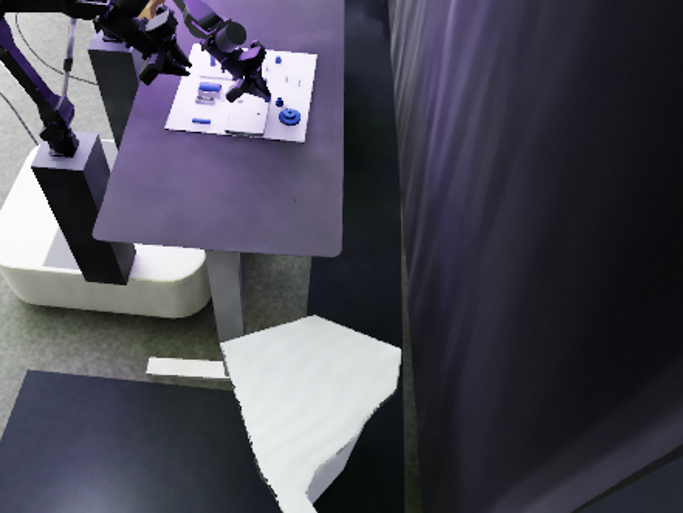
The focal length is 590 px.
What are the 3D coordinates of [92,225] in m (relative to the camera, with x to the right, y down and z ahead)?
(-0.729, -0.091, 1.656)

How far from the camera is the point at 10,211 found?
205.0cm

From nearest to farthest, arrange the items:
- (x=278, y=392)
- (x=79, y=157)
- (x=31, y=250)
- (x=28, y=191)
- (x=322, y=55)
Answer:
1. (x=278, y=392)
2. (x=79, y=157)
3. (x=322, y=55)
4. (x=31, y=250)
5. (x=28, y=191)

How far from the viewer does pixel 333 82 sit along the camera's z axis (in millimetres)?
1748

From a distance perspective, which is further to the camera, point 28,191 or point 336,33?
point 28,191

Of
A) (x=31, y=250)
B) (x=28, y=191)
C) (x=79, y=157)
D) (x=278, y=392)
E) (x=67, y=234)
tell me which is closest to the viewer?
(x=278, y=392)

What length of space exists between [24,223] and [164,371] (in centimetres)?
73.7

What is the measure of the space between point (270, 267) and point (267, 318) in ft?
0.78

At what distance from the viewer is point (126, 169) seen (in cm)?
148.0

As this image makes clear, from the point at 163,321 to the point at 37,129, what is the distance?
127.1 cm

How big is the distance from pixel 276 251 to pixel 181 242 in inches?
8.88

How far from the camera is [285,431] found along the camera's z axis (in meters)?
1.34

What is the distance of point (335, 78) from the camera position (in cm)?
176.1

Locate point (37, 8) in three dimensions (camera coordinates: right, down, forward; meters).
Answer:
(-0.624, -0.509, 1.156)

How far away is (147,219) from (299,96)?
588 mm

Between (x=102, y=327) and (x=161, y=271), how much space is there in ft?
1.31

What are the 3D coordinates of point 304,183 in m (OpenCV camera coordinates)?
(-0.098, -0.187, 1.508)

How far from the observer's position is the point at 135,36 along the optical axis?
1204 mm

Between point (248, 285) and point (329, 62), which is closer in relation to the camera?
point (329, 62)

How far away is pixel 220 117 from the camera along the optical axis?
161.5 centimetres

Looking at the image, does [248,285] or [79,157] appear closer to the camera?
[79,157]

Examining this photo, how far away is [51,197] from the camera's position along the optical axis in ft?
5.12

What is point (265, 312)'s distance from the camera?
2255mm
